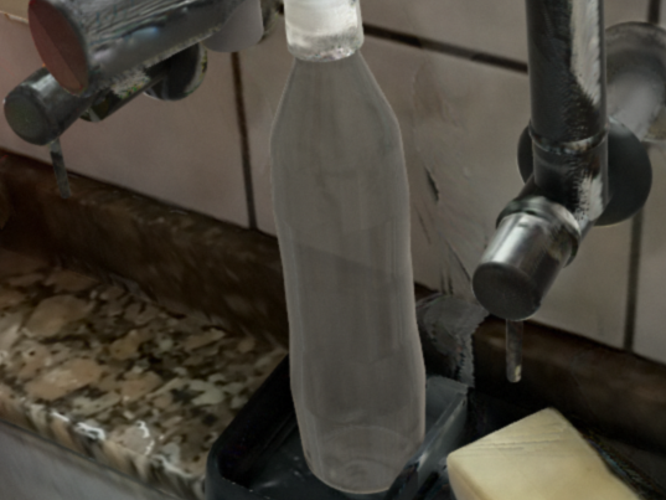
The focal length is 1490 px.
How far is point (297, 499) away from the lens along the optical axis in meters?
0.659

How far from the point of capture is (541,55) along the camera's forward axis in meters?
0.474

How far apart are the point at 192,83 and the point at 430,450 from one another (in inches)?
7.58

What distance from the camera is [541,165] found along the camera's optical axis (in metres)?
0.506

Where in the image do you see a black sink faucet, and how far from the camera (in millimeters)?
(602, 71), 480 millimeters

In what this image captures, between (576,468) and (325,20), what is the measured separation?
0.719 feet

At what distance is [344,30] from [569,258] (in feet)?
0.386

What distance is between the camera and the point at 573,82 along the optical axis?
18.75 inches

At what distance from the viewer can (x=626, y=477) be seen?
0.655 meters

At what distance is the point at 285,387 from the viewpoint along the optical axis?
706 millimetres

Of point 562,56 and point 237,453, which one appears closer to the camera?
point 562,56

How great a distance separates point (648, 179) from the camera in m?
0.529

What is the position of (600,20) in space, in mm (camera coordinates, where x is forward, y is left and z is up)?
(468, -84, 72)

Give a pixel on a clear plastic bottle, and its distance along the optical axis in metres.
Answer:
[341, 359], 0.611 metres

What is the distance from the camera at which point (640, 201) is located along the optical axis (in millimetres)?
535

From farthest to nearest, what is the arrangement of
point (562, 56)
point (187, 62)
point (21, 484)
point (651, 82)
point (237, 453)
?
1. point (21, 484)
2. point (237, 453)
3. point (187, 62)
4. point (651, 82)
5. point (562, 56)

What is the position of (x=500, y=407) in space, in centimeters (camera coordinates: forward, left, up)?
(67.6, -7.6, -7.1)

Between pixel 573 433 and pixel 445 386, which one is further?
pixel 445 386
